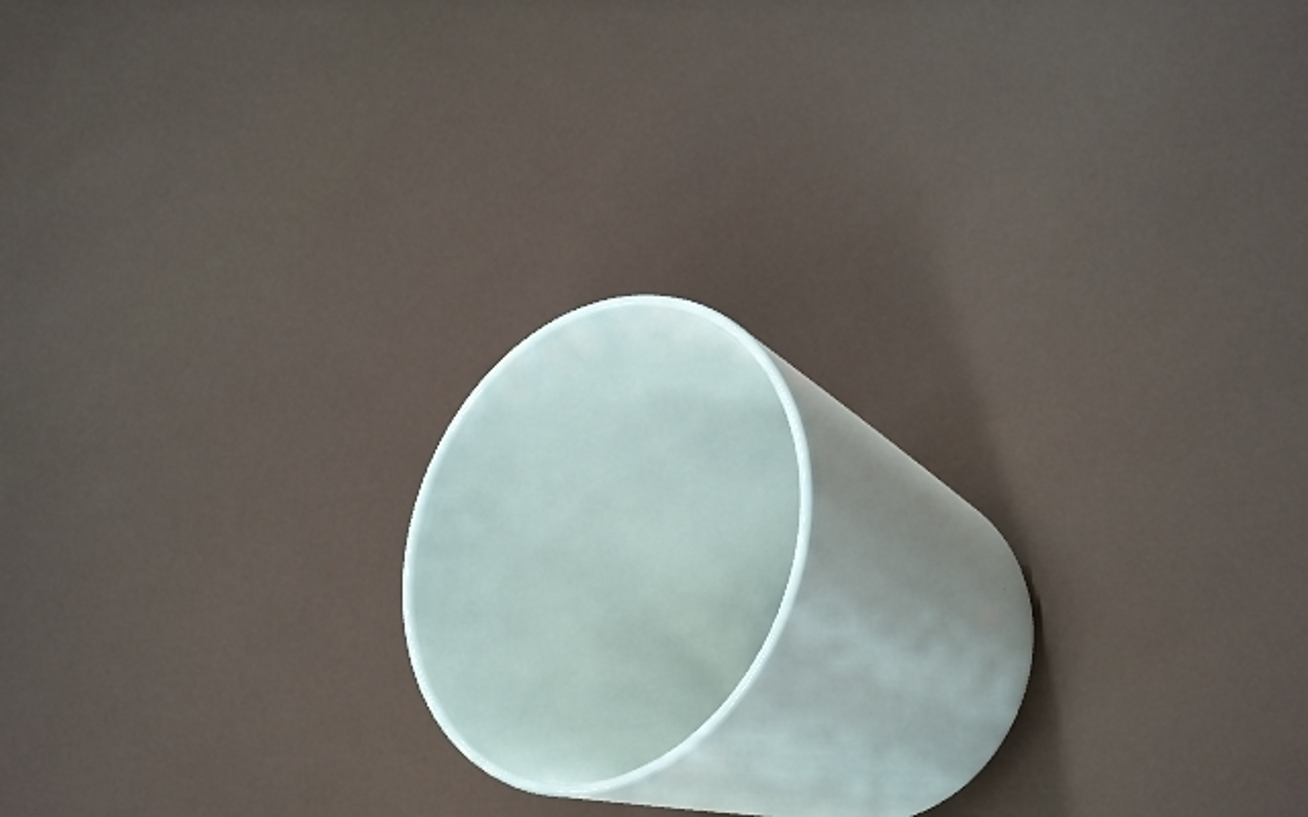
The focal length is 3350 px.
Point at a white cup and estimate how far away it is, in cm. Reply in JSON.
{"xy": [628, 495], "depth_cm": 54.9}
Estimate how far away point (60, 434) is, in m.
0.710
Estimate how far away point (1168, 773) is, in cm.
52.6
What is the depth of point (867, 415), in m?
0.581
